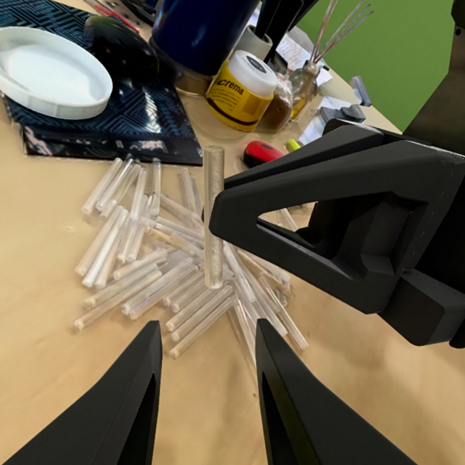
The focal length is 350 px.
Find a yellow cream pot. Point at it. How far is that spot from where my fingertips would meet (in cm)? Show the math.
Where the fingertips would meet: pixel (208, 334), depth: about 10.9 cm
Yellow cream pot: pixel (227, 88), depth: about 44.1 cm
Ahead = object depth - fingertip depth = 44.1 - 10.9 = 33.2 cm
Right of the fingertips: about 1.2 cm
Down from the fingertips: about -21.0 cm
Total distance = sqrt(ahead^2 + right^2 + down^2) = sqrt(33.2^2 + 1.2^2 + (-21.0)^2) = 39.3 cm
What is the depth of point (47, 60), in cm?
32.5
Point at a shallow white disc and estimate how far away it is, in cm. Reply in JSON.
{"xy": [56, 69], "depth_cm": 32.4}
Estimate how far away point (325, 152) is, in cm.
13.4
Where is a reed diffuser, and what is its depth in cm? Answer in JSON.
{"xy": [306, 88], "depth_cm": 54.6}
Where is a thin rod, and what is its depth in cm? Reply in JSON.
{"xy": [213, 257], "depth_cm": 12.7}
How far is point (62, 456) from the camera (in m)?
0.053
